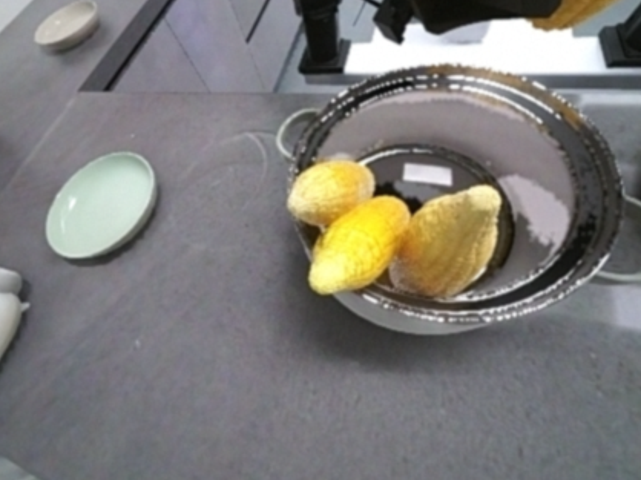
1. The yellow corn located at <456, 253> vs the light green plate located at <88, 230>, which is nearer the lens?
the yellow corn
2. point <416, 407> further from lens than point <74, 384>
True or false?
false
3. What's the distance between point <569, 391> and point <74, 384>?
573 mm
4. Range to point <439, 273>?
139 mm
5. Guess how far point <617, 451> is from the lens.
237 mm
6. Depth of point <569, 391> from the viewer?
256 mm
